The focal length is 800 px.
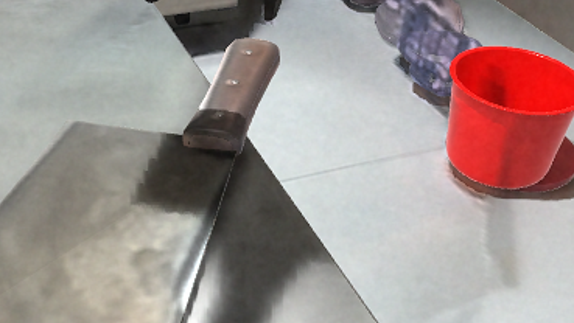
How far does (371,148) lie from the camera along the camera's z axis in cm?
186.5

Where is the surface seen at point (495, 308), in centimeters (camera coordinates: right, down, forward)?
(38.5, 27.2, 146.3)

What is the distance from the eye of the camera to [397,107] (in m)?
2.022

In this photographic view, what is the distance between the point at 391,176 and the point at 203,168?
1.382 metres

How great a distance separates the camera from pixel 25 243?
1.228 feet

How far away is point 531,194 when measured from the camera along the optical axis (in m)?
1.758

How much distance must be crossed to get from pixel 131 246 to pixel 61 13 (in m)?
0.269

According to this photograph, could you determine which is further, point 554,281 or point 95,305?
point 554,281

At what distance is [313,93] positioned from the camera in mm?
2050

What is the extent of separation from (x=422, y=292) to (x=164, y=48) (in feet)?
3.435

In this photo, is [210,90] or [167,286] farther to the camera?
[210,90]

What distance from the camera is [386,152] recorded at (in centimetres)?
185.3

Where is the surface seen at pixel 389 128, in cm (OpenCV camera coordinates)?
(25.1, -8.2, 194.2)

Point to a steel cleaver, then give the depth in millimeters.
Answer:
(142, 202), 401 millimeters

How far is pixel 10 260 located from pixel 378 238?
1282mm

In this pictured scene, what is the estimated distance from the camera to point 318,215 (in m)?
1.650

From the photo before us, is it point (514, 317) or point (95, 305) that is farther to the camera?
point (514, 317)

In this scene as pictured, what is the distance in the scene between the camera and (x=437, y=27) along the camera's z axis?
2.295 metres
